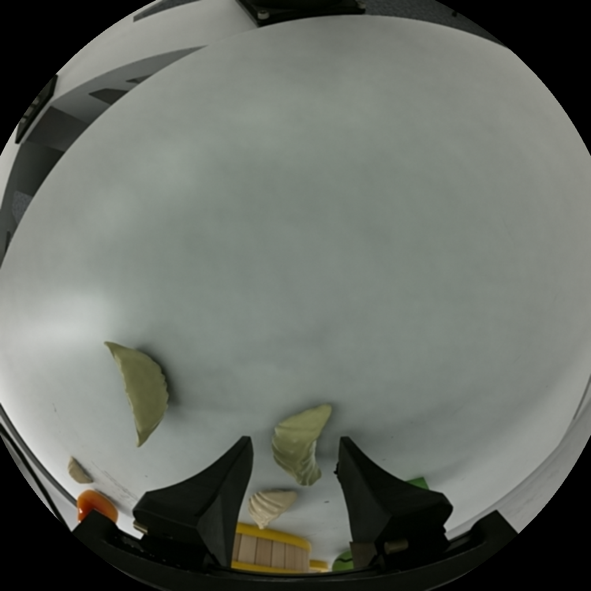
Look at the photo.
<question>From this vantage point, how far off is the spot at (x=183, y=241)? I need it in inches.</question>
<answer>3.7</answer>
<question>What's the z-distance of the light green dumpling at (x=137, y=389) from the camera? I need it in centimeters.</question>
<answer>8.7</answer>
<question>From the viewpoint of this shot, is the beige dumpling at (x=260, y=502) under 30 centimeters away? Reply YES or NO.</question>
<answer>YES</answer>
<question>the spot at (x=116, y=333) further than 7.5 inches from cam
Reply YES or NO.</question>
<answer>NO</answer>
